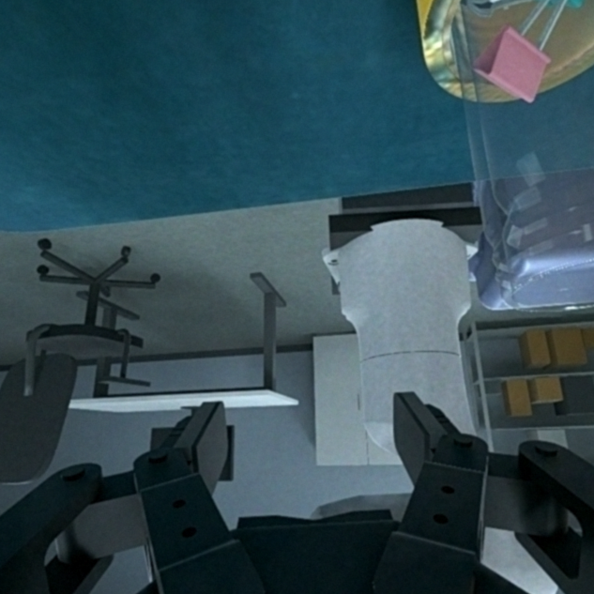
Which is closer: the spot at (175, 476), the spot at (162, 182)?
the spot at (175, 476)
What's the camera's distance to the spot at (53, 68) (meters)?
around 0.279 metres
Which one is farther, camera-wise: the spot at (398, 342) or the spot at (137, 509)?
the spot at (398, 342)
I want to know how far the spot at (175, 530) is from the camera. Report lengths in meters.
around 0.068 metres
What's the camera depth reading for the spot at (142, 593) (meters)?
around 0.063 metres
